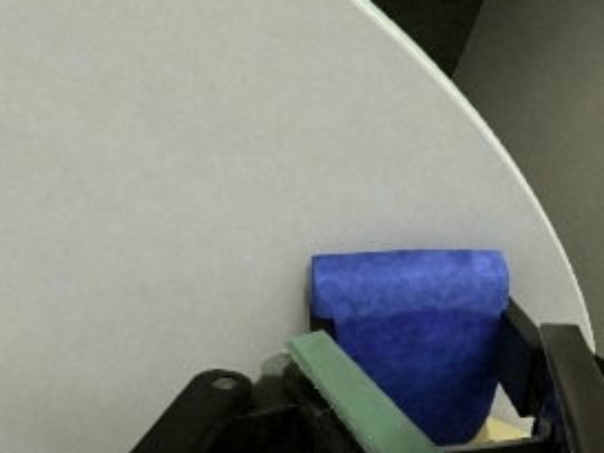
**Question:** I want to know how far the point at (341, 133) is from the camera. Answer in mm. Reply in plain English.
**Answer:** The camera depth at the point at (341, 133) is 127 millimeters.

**Question:** Could you estimate how far the point at (574, 180) is from the camera? Answer in mm. Reply in plain English.
**Answer:** The depth of the point at (574, 180) is 729 millimeters.

**Question:** distance from the point at (160, 109) to the point at (160, 405)? Answer in mm. Reply in plain English.
**Answer:** The distance from the point at (160, 109) to the point at (160, 405) is 132 millimeters.

**Question:** Has the point at (160, 109) got more than 90 millimeters of space between it and the camera? Reply YES or NO.
**Answer:** YES

**Question:** Which sits closer to the camera, the point at (317, 345) or the point at (160, 405), in this frame? Reply in plain English.
**Answer:** Weighing the point at (317, 345) against the point at (160, 405) for camera distance, the nearer is the point at (317, 345).

**Question:** how far away is the point at (344, 96) from the camera in this shot
Answer in mm. Reply in plain English.
**Answer:** The range from the camera to the point at (344, 96) is 120 millimeters.

**Question:** How far from the point at (344, 96) is the point at (341, 133)? Answer in mm. Reply in plain English.
**Answer:** The point at (341, 133) and the point at (344, 96) are 10 millimeters apart.

